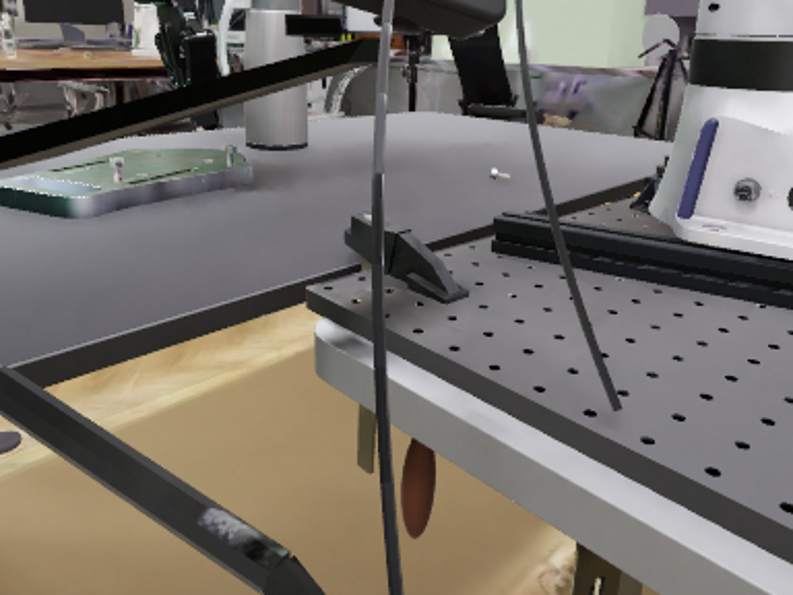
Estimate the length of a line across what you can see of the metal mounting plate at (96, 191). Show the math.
True span ≈ 27.6 cm
Edges: (3, 206), (243, 155)
Apparent span = sqrt((243 - 3)^2 + (206 - 155)^2) = 245 px
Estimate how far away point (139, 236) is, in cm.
58.1
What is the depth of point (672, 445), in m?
0.31
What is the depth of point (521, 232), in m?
0.55
